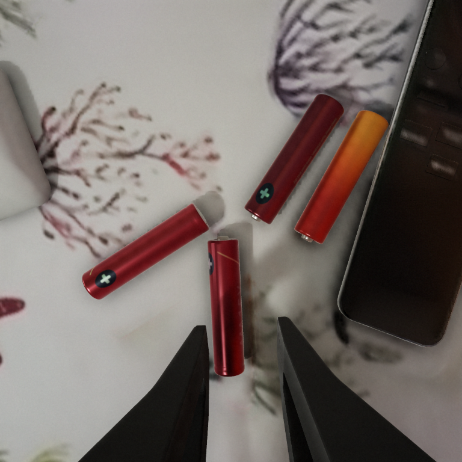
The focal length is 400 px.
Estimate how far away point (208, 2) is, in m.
0.130
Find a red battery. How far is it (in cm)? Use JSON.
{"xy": [221, 329], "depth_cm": 12.4}
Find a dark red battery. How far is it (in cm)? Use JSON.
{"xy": [275, 195], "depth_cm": 12.1}
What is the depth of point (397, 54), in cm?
13.0
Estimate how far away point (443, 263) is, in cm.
12.4
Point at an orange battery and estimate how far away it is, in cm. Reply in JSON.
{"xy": [348, 152], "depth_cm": 12.1}
